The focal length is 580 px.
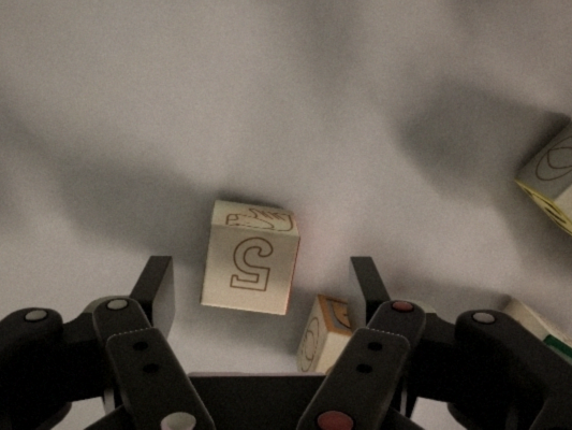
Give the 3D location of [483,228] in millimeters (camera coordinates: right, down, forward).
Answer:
(78, 5, 232)

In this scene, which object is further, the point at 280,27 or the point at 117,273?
the point at 117,273

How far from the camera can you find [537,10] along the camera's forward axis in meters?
0.207

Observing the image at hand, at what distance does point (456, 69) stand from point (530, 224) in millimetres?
69

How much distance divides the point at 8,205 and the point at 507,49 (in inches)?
7.55

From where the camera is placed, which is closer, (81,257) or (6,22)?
(6,22)

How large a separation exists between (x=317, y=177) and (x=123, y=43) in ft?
0.277

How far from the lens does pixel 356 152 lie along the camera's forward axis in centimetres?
21.8

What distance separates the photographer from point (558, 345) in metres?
0.214

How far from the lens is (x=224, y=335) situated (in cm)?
23.8

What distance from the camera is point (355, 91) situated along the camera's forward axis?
0.211 metres

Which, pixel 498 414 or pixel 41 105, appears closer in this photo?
pixel 498 414

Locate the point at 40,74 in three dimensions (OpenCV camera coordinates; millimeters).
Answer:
(-86, -49, 201)

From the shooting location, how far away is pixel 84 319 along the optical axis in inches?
5.86

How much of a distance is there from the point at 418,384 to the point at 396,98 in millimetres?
109

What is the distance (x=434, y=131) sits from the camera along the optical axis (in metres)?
0.218

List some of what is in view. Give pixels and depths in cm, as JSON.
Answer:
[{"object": "cube", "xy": [239, 274], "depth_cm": 19.7}]

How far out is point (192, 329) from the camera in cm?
23.6
